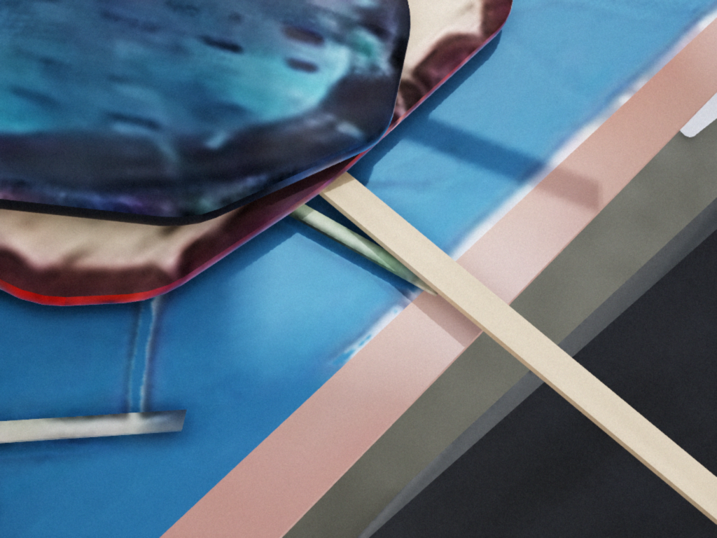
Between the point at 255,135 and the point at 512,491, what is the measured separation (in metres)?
0.500

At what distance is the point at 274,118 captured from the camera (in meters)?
0.228

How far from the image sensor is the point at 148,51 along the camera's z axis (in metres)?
0.226

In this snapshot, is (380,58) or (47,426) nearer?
(47,426)

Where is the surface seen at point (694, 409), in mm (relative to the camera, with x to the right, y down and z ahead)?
(164, 68, 548)

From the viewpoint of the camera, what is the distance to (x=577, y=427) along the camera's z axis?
61.2cm

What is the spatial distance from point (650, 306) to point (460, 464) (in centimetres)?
21.6

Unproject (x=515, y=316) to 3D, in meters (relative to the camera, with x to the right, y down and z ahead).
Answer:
(0.032, 0.010, 0.232)

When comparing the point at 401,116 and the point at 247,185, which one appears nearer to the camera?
the point at 247,185

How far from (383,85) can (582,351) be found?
1.180ft

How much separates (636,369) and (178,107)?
38.7 cm

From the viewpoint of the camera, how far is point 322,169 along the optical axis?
22.9 cm

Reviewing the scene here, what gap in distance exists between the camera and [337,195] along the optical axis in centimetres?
23.3

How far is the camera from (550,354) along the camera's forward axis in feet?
0.754

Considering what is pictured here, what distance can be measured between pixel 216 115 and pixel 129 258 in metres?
0.036

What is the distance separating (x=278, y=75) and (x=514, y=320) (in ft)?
0.232

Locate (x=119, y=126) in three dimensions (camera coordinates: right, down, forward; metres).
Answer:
(-0.046, -0.027, 0.215)

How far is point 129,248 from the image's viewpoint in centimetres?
20.7

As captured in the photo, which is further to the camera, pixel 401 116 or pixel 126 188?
pixel 401 116

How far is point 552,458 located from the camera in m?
0.641

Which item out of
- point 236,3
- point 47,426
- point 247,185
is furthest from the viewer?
point 236,3

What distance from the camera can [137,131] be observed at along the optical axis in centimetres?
21.5

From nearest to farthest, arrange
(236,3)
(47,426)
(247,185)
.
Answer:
1. (47,426)
2. (247,185)
3. (236,3)
